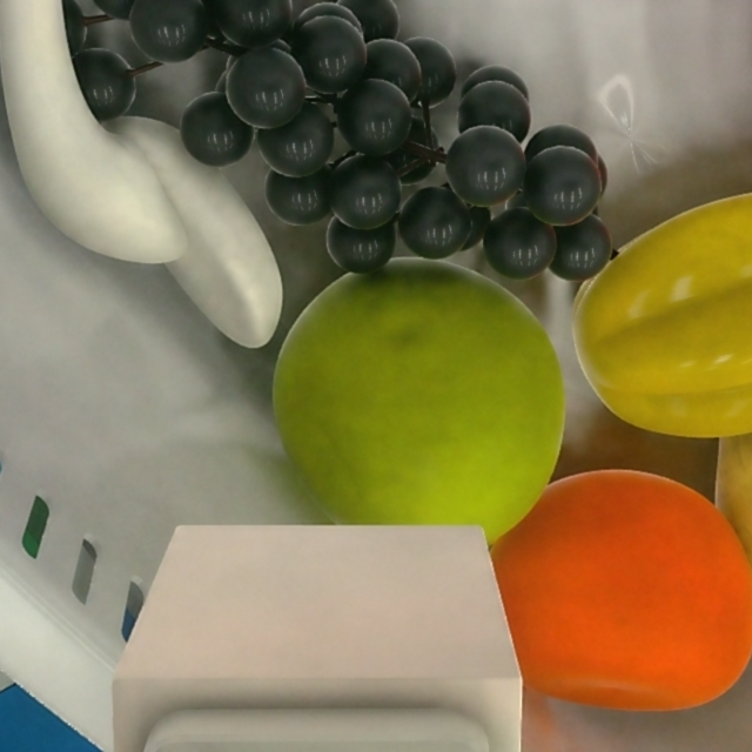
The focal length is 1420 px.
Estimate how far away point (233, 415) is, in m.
0.34
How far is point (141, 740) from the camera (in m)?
0.11
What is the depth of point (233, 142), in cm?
30.6
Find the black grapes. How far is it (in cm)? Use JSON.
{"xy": [414, 75], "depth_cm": 31.2}
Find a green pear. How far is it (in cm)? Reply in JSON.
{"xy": [366, 408], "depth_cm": 31.2}
